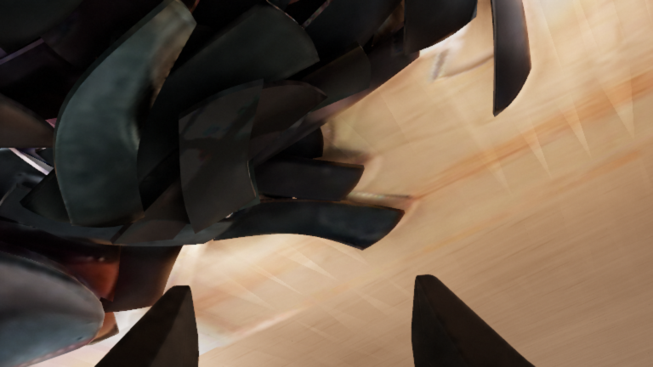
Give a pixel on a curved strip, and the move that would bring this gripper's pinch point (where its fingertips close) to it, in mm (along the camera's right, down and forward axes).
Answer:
[99, 98], offset (-35, -35, 4)

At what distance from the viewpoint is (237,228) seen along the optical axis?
0.702 ft

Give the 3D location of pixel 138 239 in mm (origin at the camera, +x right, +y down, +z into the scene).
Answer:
(-45, 13, 169)

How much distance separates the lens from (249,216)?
209 millimetres

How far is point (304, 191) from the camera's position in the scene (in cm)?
19.9

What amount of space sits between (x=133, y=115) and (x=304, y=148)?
71 millimetres

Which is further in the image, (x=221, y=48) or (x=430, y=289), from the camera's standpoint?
(x=221, y=48)

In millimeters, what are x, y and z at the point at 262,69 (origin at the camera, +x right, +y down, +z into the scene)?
(-12, -22, 135)

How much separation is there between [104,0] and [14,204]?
79 mm

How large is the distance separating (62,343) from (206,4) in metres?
0.143

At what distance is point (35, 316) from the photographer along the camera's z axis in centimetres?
20.8

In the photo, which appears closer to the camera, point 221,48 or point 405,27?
point 221,48

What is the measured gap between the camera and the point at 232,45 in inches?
5.01

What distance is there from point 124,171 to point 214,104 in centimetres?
2.5

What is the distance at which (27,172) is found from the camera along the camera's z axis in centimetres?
16.7

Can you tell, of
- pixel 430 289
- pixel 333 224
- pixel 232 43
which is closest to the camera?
pixel 430 289

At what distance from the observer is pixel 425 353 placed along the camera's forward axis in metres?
0.106

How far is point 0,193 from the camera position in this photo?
17.3 cm
